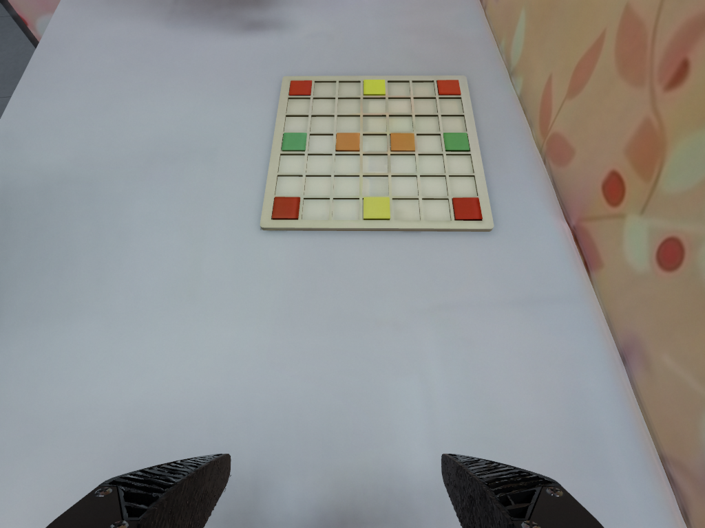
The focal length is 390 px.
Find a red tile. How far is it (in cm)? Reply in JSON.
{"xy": [460, 206], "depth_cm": 37.1}
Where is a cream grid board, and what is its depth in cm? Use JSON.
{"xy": [389, 174], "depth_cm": 39.3}
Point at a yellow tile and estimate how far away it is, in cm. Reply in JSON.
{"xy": [381, 209], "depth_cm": 37.1}
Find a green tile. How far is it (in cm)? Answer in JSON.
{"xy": [296, 138], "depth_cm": 41.7}
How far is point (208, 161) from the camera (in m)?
0.412
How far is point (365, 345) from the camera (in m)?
0.315
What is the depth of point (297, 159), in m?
0.408
